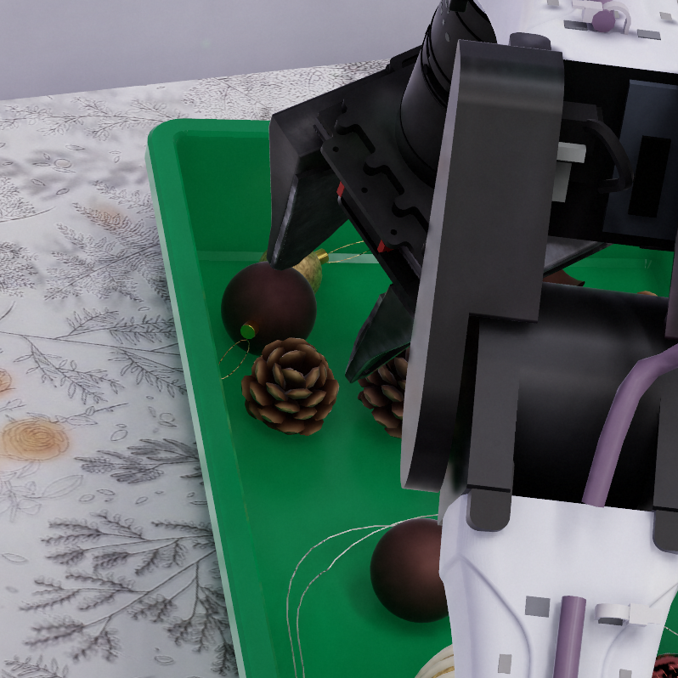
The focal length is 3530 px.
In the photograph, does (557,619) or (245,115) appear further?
(245,115)

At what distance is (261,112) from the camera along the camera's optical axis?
5.316 feet

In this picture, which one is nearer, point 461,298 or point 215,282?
point 461,298

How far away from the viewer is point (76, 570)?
135.4 centimetres

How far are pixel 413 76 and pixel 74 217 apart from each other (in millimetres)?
293

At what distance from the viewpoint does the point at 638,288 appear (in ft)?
5.069

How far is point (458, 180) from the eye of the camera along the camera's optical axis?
958 millimetres

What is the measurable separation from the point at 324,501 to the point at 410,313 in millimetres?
130

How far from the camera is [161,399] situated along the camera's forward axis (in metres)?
1.444

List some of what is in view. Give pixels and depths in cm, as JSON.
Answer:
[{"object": "brown ball ornament", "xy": [260, 322], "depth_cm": 144.5}, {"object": "pine cone", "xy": [278, 395], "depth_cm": 140.8}]

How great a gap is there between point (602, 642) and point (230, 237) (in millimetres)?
592

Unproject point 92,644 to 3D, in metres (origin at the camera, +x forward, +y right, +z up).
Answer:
(1.322, -0.092, -0.114)

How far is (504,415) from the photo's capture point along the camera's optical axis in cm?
96.0

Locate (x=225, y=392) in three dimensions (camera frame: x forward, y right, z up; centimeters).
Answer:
(144.9, -4.7, -2.2)

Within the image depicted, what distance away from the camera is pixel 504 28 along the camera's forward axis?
1081 mm

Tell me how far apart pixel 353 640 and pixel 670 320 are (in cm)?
40.3

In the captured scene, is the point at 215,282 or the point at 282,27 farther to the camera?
the point at 282,27

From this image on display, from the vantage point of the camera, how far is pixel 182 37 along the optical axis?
162.6cm
